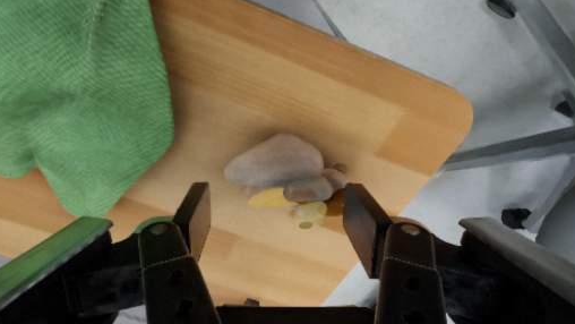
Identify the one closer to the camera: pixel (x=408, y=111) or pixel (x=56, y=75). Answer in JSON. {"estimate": "pixel (x=56, y=75)"}
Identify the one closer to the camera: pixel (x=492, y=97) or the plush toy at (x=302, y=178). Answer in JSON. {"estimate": "plush toy at (x=302, y=178)"}
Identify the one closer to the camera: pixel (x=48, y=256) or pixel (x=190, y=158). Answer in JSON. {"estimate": "pixel (x=48, y=256)"}
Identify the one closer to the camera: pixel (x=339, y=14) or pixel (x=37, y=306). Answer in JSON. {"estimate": "pixel (x=37, y=306)"}
